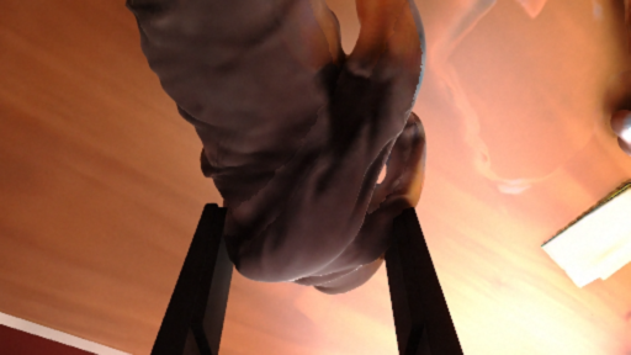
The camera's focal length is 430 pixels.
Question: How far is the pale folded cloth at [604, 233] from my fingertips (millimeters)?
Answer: 247 mm

